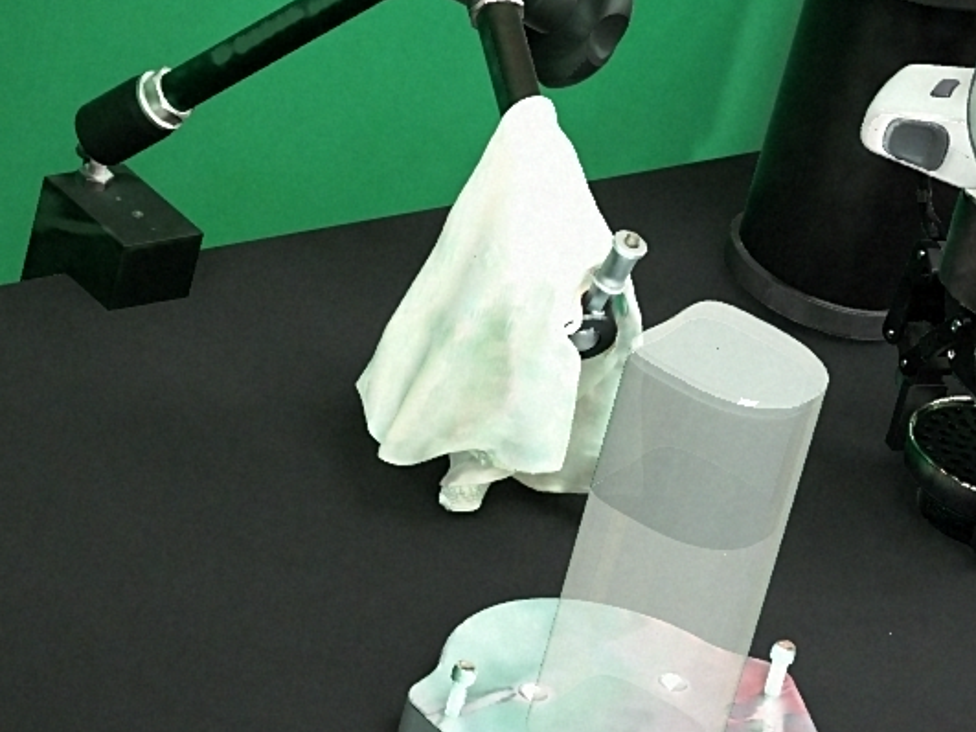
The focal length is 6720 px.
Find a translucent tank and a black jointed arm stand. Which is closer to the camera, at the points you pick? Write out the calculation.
Translucent tank: pixel (710, 567), depth: about 282.8 cm
Black jointed arm stand: pixel (149, 241), depth: about 314.8 cm
Compare the depths: 282.8 < 314.8
Closer: translucent tank
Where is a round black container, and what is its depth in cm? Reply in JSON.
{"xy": [962, 506], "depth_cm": 316.4}
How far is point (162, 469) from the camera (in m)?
3.04
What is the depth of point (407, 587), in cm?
301.1
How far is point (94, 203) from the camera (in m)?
3.17
